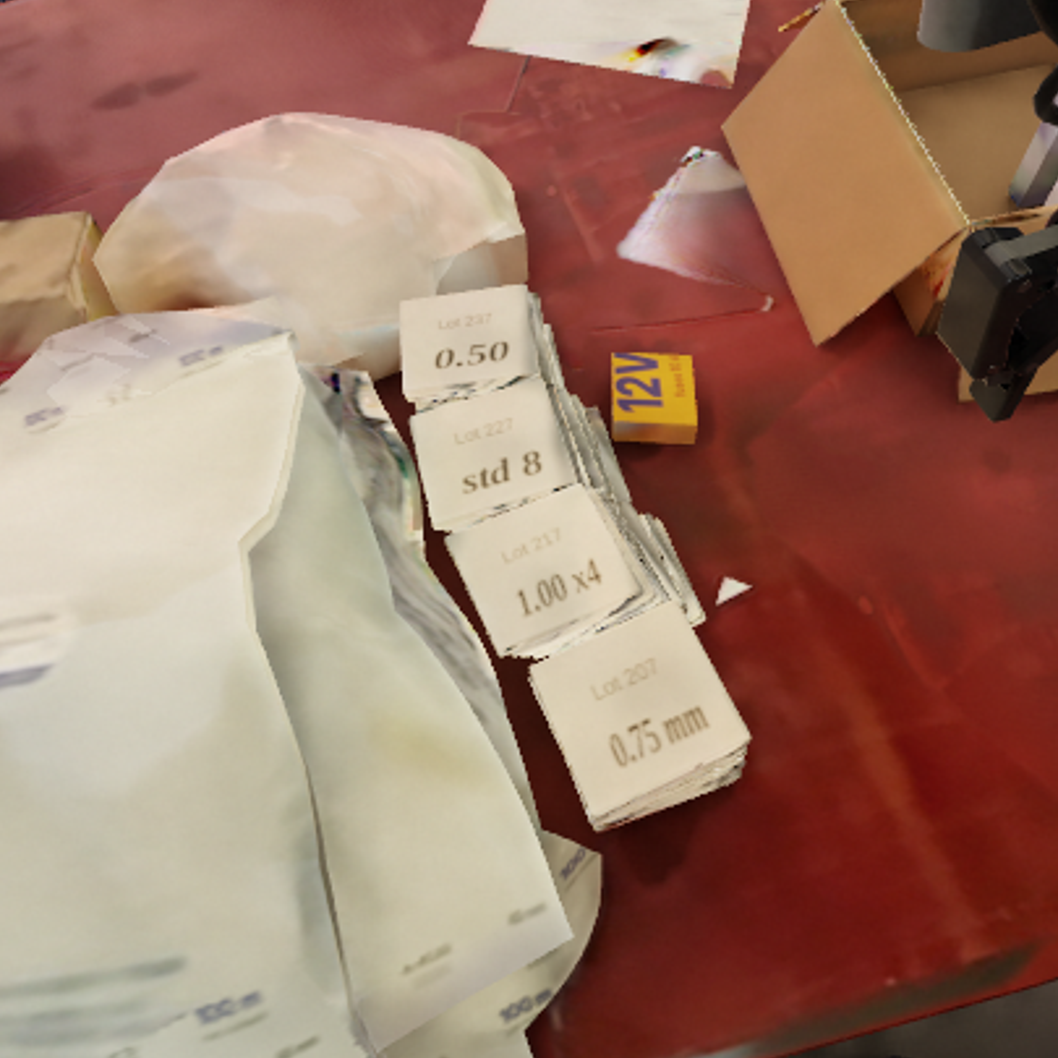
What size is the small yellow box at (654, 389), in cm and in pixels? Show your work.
Actual size: about 6.4 cm
Endpoints: (654, 355), (654, 440)
Size in pixels = 440 - 355 = 85 px
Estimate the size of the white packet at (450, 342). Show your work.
Actual size: about 8.7 cm
Endpoints: (402, 349), (532, 332)
Size in pixels = sqrt((532 - 402)^2 + (349 - 332)^2) = 131 px
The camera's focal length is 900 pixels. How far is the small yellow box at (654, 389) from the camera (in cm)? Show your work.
Depth = focal length * actual size / size in pixels = 900 * 6.4 / 85 = 67.8 cm
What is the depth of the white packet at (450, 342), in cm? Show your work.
Depth = focal length * actual size / size in pixels = 900 * 8.7 / 131 = 59.8 cm
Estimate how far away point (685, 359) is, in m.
0.661
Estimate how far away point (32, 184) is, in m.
0.904
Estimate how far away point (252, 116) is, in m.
0.916
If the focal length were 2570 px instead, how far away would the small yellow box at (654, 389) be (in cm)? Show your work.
Depth = focal length * actual size / size in pixels = 2570 * 6.4 / 85 = 193.5 cm
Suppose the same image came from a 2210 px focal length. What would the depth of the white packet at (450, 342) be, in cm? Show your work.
Depth = focal length * actual size / size in pixels = 2210 * 8.7 / 131 = 146.8 cm
